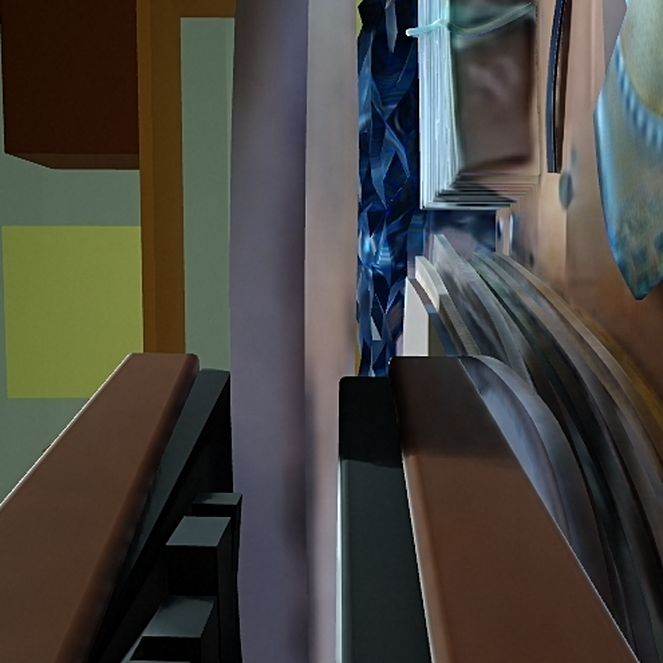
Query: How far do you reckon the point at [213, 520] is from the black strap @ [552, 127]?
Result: 32.8 cm
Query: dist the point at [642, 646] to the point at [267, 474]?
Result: 15.5 cm
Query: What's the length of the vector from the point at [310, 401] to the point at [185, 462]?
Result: 1.0 cm
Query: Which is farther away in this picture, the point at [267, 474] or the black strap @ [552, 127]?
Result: the black strap @ [552, 127]
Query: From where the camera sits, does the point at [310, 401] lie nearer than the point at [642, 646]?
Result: yes
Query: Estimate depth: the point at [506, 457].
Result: 4.6 cm
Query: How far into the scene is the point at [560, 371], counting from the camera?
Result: 26.6 cm
